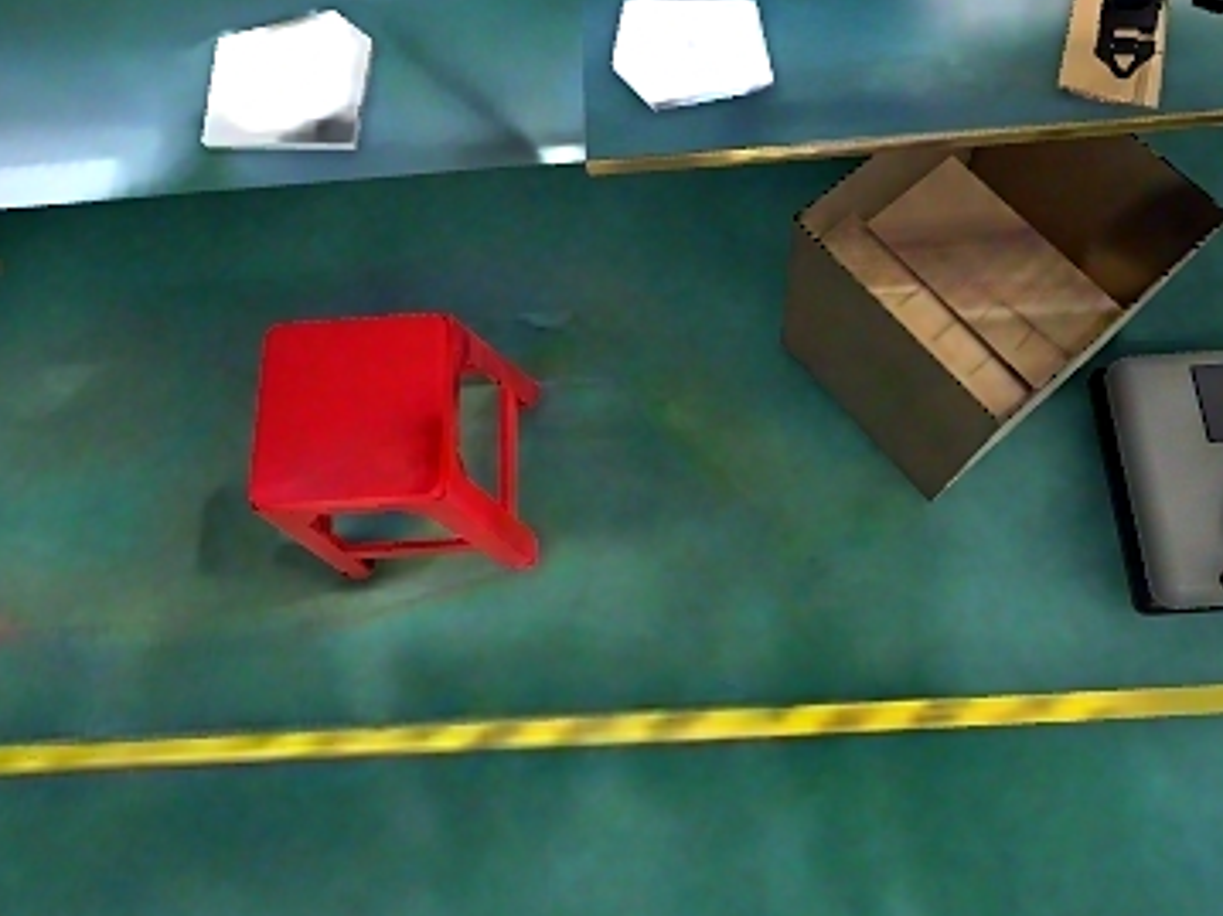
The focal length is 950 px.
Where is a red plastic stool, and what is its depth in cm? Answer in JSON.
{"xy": [352, 383], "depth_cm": 155.9}
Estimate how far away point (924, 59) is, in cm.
132.0
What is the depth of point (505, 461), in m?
1.830
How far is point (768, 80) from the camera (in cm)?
130.5
